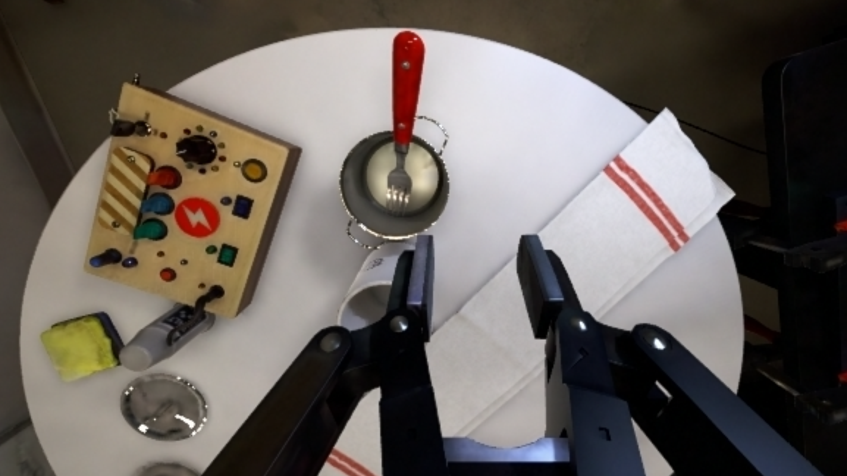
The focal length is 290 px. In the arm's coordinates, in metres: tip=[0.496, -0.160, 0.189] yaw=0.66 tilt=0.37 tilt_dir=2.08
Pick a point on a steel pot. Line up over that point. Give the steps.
Steel pot: pixel (357, 200)
Going straight down, the gripper lands at: (449, 183)
Error right in the image ≈ -0.092 m
Error up in the image ≈ -0.009 m
Image right, in the arm's axes = (cos(yaw), sin(yaw)) = (cos(0.66), sin(0.66)) = (0.790, 0.613)
Image up, in the arm's axes = (-sin(yaw), cos(yaw)) = (-0.613, 0.790)
Move = error right × image right + error up × image up = -0.092 × (0.790, 0.613) + (-0.009) × (-0.613, 0.790) = (-0.067, -0.064) m
Goal = tip + move = (0.496, -0.160) + (-0.067, -0.064) = (0.429, -0.224) m
Distance to move = √((-0.067)² + (-0.064)²) = 0.093 m
Lined up before the move (within 0.02 m)? 0.093 ≥ 0.02, so no
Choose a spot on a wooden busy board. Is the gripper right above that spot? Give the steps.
Wooden busy board: pixel (220, 215)
Going straight down, the gripper lands at: (449, 183)
Error right in the image ≈ -0.227 m
Error up in the image ≈ -0.024 m
Image right, in the arm's axes = (cos(yaw), sin(yaw)) = (cos(0.66), sin(0.66)) = (0.790, 0.613)
Image up, in the arm's axes = (-sin(yaw), cos(yaw)) = (-0.613, 0.790)
Move = error right × image right + error up × image up = -0.227 × (0.790, 0.613) + (-0.024) × (-0.613, 0.790) = (-0.165, -0.158) m
Goal = tip + move = (0.496, -0.160) + (-0.165, -0.158) = (0.331, -0.318) m
Distance to move = √((-0.165)² + (-0.158)²) = 0.228 m
Lined up (within 0.02 m)? 0.228 ≥ 0.02, so no
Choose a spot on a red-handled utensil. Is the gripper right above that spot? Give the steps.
Red-handled utensil: pixel (402, 105)
Going straight down, the gripper lands at: (449, 183)
Error right in the image ≈ -0.039 m
Error up in the image ≈ 0.071 m
Image right, in the arm's axes = (cos(yaw), sin(yaw)) = (cos(0.66), sin(0.66)) = (0.790, 0.613)
Image up, in the arm's axes = (-sin(yaw), cos(yaw)) = (-0.613, 0.790)
Move = error right × image right + error up × image up = -0.039 × (0.790, 0.613) + 0.071 × (-0.613, 0.790) = (-0.074, 0.032) m
Goal = tip + move = (0.496, -0.160) + (-0.074, 0.032) = (0.422, -0.128) m
Distance to move = √((-0.074)² + 0.032²) = 0.081 m
Lined up (within 0.02 m)? 0.081 ≥ 0.02, so no
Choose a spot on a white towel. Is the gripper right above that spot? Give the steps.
White towel: pixel (602, 216)
Going straight down, the gripper lands at: (449, 183)
Error right in the image ≈ 0.177 m
Error up in the image ≈ -0.040 m
Image right, in the arm's axes = (cos(yaw), sin(yaw)) = (cos(0.66), sin(0.66)) = (0.790, 0.613)
Image up, in the arm's axes = (-sin(yaw), cos(yaw)) = (-0.613, 0.790)
Move = error right × image right + error up × image up = 0.177 × (0.790, 0.613) + (-0.040) × (-0.613, 0.790) = (0.164, 0.077) m
Goal = tip + move = (0.496, -0.160) + (0.164, 0.077) = (0.660, -0.083) m
Distance to move = √(0.164² + 0.077²) = 0.181 m
Lined up (within 0.02 m)? 0.181 ≥ 0.02, so no
